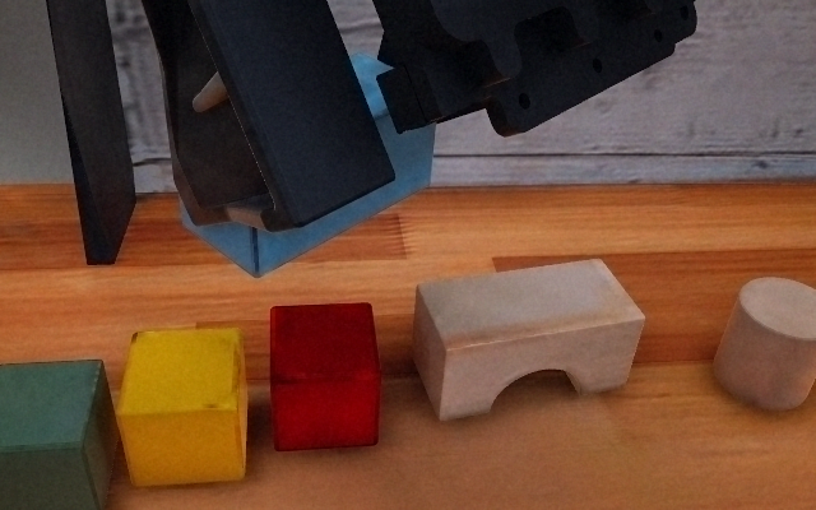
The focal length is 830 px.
distance from camera to the red block @ (342, 389) in inches? Round it.
9 inches
How wide is the red block @ (342, 389), so I know how far to open the claw in inches? Round it.
1 inch
3 inches wide hole, the yellow block @ (166, 385) pass or not
Return a boolean.
true
Find the distance between the wooden arch block @ (582, 333) and the camera. Use inches. Round it.
9 inches
